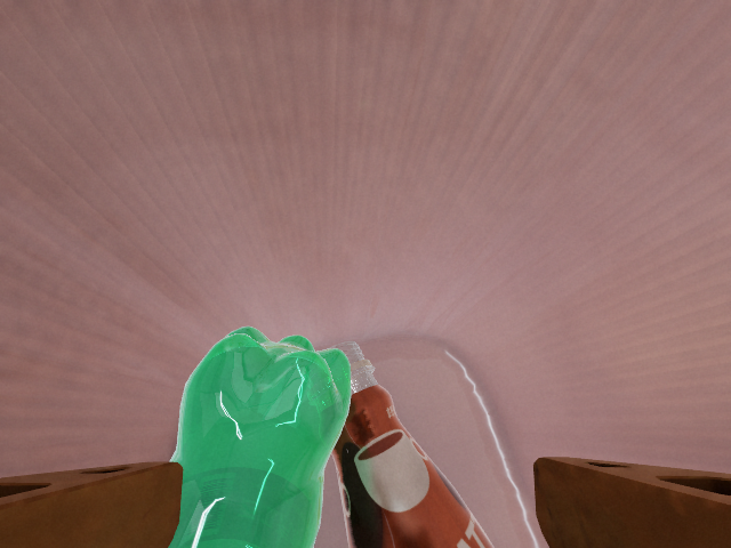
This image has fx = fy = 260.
Question: Determine whether the surface at [621, 499] is positioned at a distance of less than 1 inch from the camera.
Answer: no

Question: What's the spatial distance between the surface at [640, 467] and the surface at [363, 510]? Use inches. Digits only.
Answer: 3.9

Question: How far does the surface at [597, 493] lie from the point of view of this shot? Use inches. Digits only.
Answer: 1.6

Question: Figure out whether the surface at [390, 478] or the surface at [640, 467] is nearer the camera.
Answer: surface at [640, 467]

Question: Identify whichever of the surface at [29, 477] and the surface at [363, 510] lies farther from the camera.
Answer: surface at [363, 510]

Question: From this vantage point, how far off is the surface at [400, 513]? Use inches. Digits only.
Answer: 3.9

Question: The surface at [621, 499] from the surface at [29, 477], distance? Use inches. Digits only.
Answer: 3.5

Question: Estimate the distance that separates the surface at [390, 478] and the surface at [400, 513]. Use inches. Digits only.
Answer: 0.4

